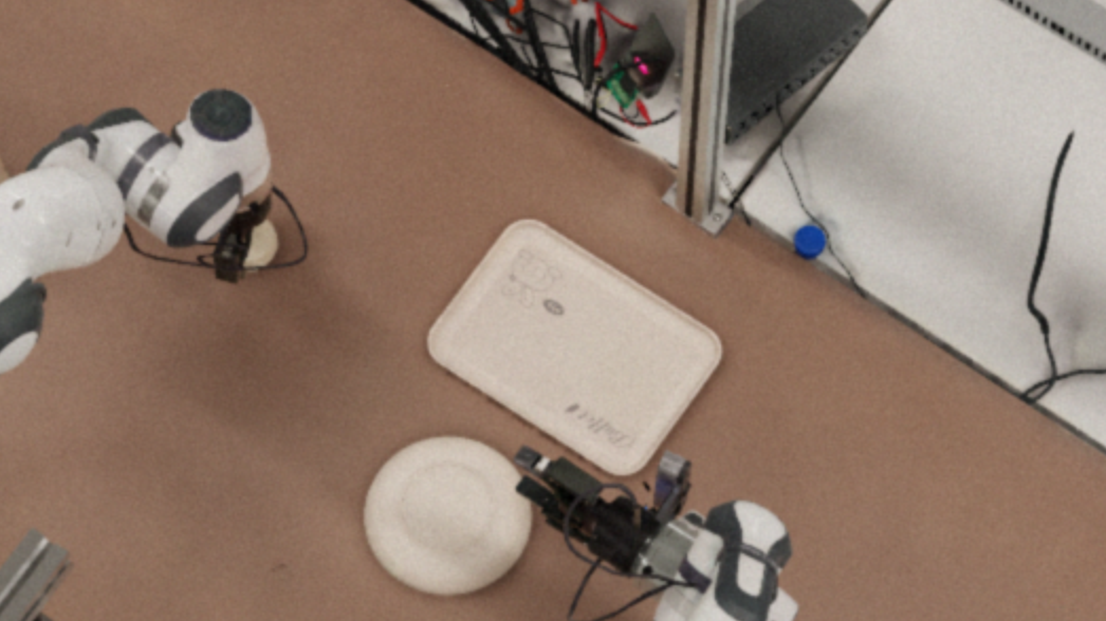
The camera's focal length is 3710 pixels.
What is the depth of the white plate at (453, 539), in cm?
435.8
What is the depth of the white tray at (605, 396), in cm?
454.1
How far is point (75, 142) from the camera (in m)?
4.036
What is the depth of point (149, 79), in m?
4.539
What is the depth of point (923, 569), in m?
4.374
